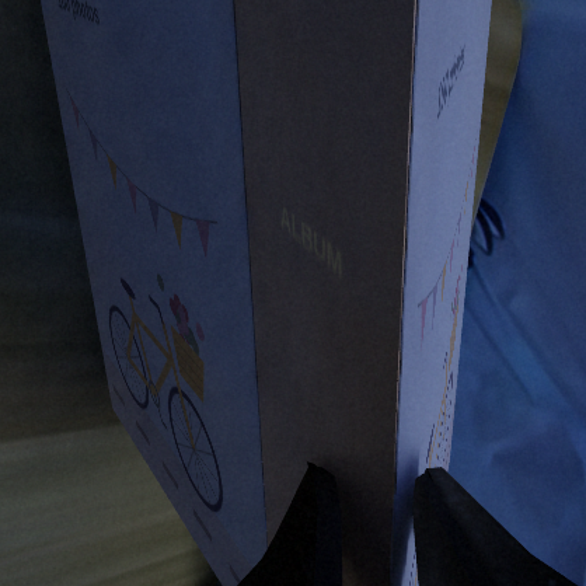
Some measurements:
How far away from the viewer does the spot at 550,299 sit? Give it in mm. Answer in JSON. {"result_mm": 510}
Compare the depth of the spot at 342,129 and the spot at 118,260. Which is farther? Answer in JSON. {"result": "spot at 118,260"}
Let me know the depth of the spot at 532,432. Give it in mm. Answer in JSON. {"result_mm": 525}
camera distance: the spot at 571,118 less than the spot at 313,394? Answer in JSON. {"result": false}
